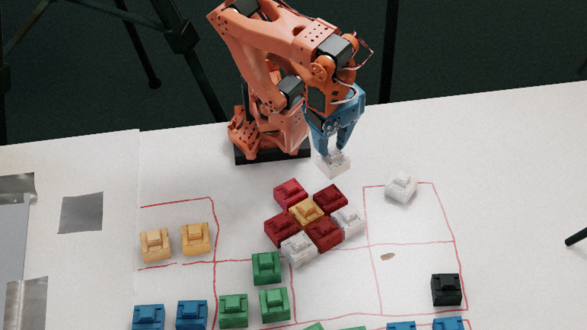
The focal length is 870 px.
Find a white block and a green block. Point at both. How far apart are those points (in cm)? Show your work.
White block: at (330, 165), depth ≈ 107.0 cm
Green block: at (237, 316), depth ≈ 96.2 cm
Difference across the image ≈ 18.5 cm
Depth difference = 107.0 - 96.2 = 10.8 cm
Straight-line distance = √(difference across the image² + depth difference²) = √(18.5² + 10.8²) = 21.4 cm
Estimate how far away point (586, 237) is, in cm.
105.8
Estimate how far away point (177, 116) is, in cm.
220.5
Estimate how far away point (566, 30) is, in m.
2.527
